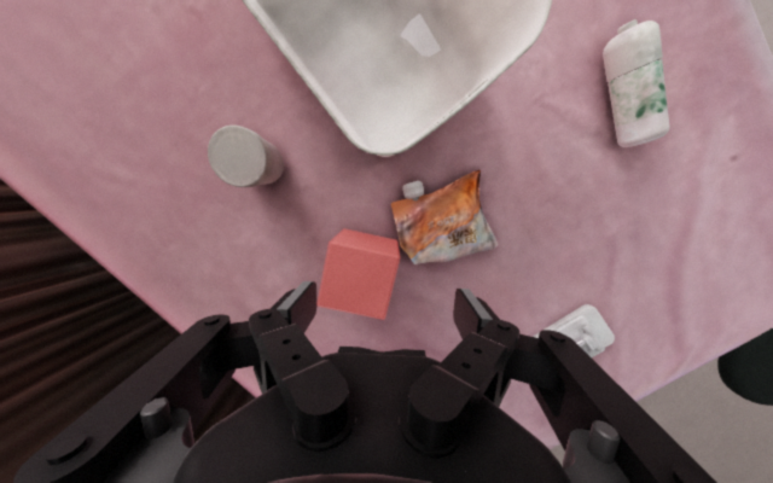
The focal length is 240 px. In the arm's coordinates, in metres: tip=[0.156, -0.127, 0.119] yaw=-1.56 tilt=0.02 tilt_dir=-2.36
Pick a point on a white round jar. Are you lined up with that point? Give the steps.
White round jar: pixel (277, 174)
Spot straight below the gripper: (386, 259)
Error right in the image ≈ -0.125 m
Error up in the image ≈ 0.075 m
Image right, in the arm's axes = (cos(yaw), sin(yaw)) = (cos(-1.56), sin(-1.56)) = (0.011, -1.000)
Image up, in the arm's axes = (-sin(yaw), cos(yaw)) = (1.000, 0.011)
Move = error right * image right + error up * image up = -0.125 * (0.011, -1.000) + 0.075 * (1.000, 0.011) = (0.074, 0.126) m
Target = tip + move = (0.156, -0.127) + (0.074, 0.126) = (0.230, -0.001) m
Distance to move = sqrt(0.074^2 + 0.126^2) = 0.146 m
Lined up (within 0.02 m)? 0.146 >= 0.02, so no
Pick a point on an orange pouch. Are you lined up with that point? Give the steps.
Orange pouch: pixel (433, 216)
Spot straight below the gripper: (386, 259)
Error right in the image ≈ 0.048 m
Error up in the image ≈ 0.037 m
Image right, in the arm's axes = (cos(yaw), sin(yaw)) = (cos(-1.56), sin(-1.56)) = (0.011, -1.000)
Image up, in the arm's axes = (-sin(yaw), cos(yaw)) = (1.000, 0.011)
Move = error right * image right + error up * image up = 0.048 * (0.011, -1.000) + 0.037 * (1.000, 0.011) = (0.038, -0.048) m
Target = tip + move = (0.156, -0.127) + (0.038, -0.048) = (0.194, -0.175) m
Distance to move = sqrt(0.038^2 + (-0.048)^2) = 0.061 m
Lined up (within 0.02 m)? 0.061 >= 0.02, so no
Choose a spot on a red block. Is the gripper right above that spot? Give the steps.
Red block: pixel (358, 277)
Spot straight below the gripper: (386, 259)
Error right in the image ≈ -0.027 m
Error up in the image ≈ -0.019 m
Image right, in the arm's axes = (cos(yaw), sin(yaw)) = (cos(-1.56), sin(-1.56)) = (0.011, -1.000)
Image up, in the arm's axes = (-sin(yaw), cos(yaw)) = (1.000, 0.011)
Move = error right * image right + error up * image up = -0.027 * (0.011, -1.000) + (-0.019) * (1.000, 0.011) = (-0.019, 0.027) m
Target = tip + move = (0.156, -0.127) + (-0.019, 0.027) = (0.137, -0.100) m
Distance to move = sqrt((-0.019)^2 + 0.027^2) = 0.033 m
Lined up (within 0.02 m)? 0.033 >= 0.02, so no
